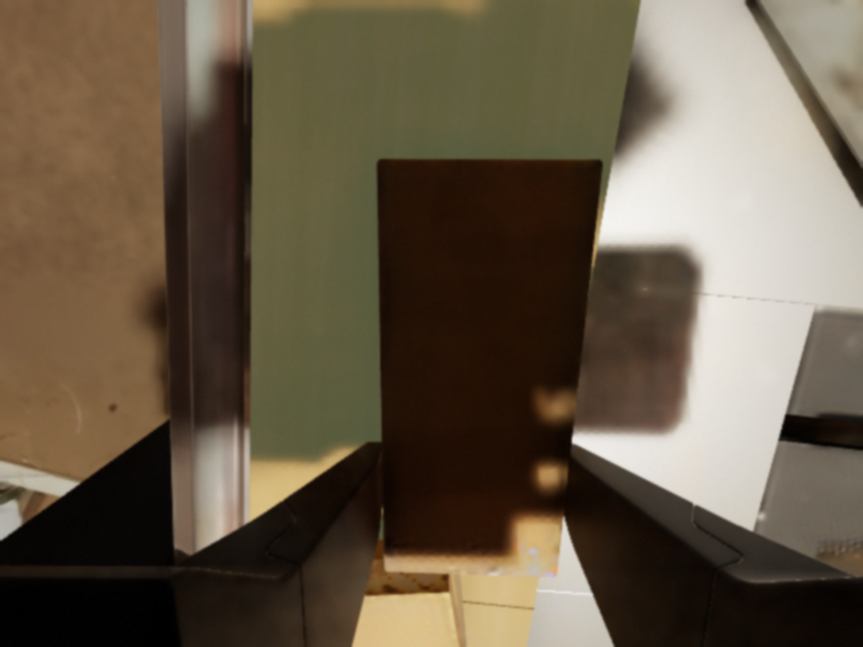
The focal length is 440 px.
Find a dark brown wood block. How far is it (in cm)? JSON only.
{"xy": [494, 237], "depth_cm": 8.5}
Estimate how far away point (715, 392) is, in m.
0.152
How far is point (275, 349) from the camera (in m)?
0.131
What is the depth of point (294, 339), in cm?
13.1
